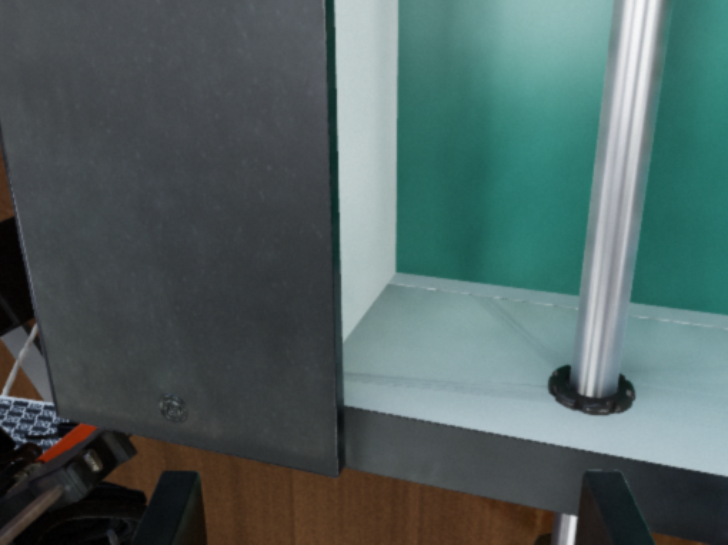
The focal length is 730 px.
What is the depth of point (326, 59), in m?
0.193
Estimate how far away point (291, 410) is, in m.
0.241
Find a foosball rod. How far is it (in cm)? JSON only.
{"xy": [633, 12], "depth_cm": 19.7}
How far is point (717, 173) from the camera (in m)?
0.284
